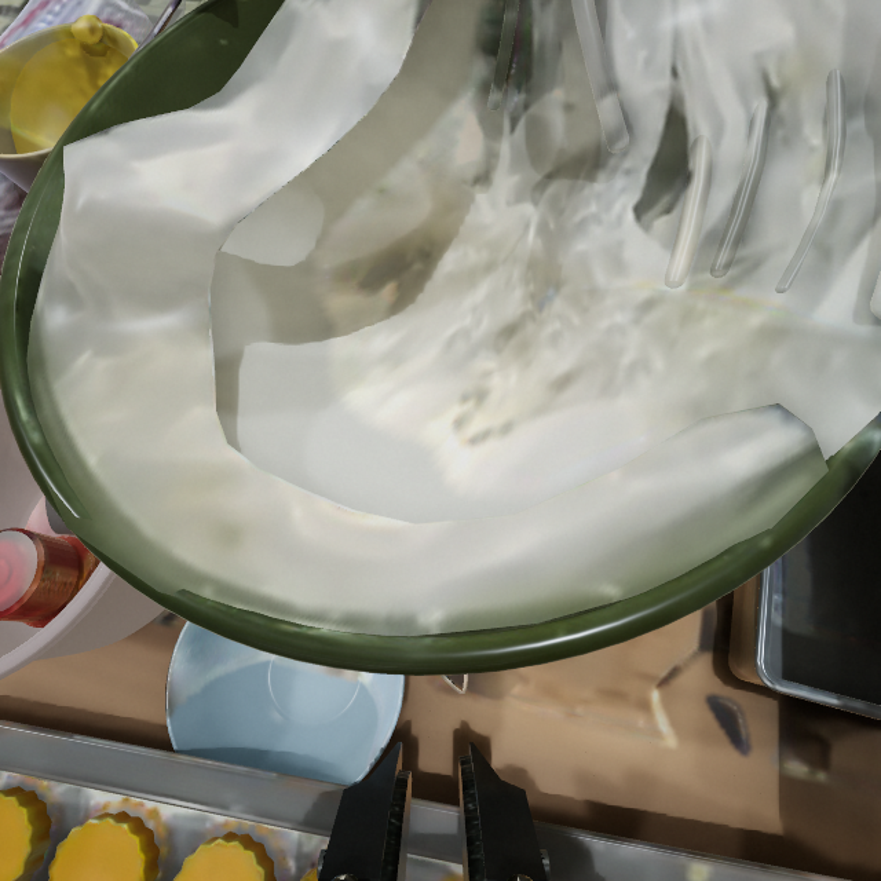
- how far sideways is the spot at pixel (606,86) from the tool tip
Use a full sentence.
- I need to move sideways to line up with the spot at pixel (606,86), and the move is 5.3 centimeters to the right.
- i need the depth for the spot at pixel (606,86)
Use a full sentence.
- The range from the camera to the spot at pixel (606,86) is 16.9 centimeters.
- Alignment to the spot at pixel (459,30), two components please: lateral and vertical. Use a full sentence.
- To line the gripper up with the spot at pixel (459,30), it should move 0.8 centimeters to the right and 23.6 centimeters up.
- You're trying to reach the spot at pixel (459,271). Move left or right? Use a full sentence.
- The lateral correction needed for the spot at pixel (459,271) is to the right.
